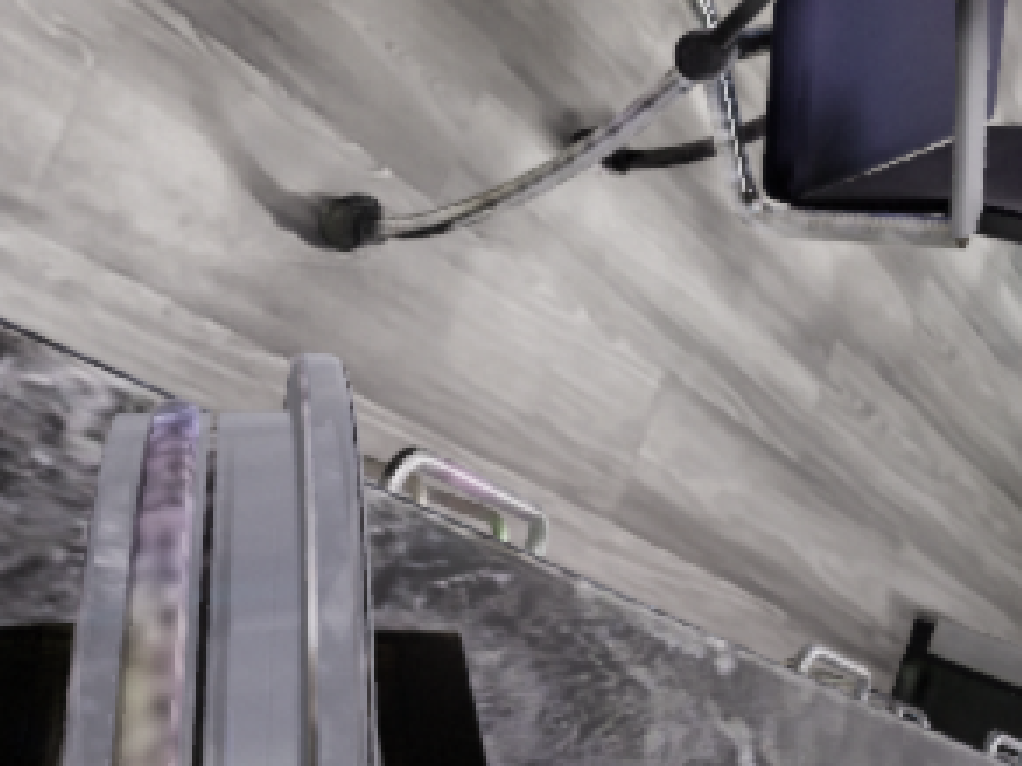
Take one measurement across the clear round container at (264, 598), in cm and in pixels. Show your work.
Actual span ≈ 1.9 cm
Opposite edges: (77, 598), (371, 598)
Span in the image = 371 − 77 = 294 px
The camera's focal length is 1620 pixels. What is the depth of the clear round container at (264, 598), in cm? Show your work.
Depth = focal length × actual span / span in the image = 1620 × 1.9 / 294 = 10.5 cm
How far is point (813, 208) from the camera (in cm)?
131.9
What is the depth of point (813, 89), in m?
1.31
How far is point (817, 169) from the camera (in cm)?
134.0
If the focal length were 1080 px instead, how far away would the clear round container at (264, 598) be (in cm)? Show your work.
Depth = focal length × actual span / span in the image = 1080 × 1.9 / 294 = 7.0 cm
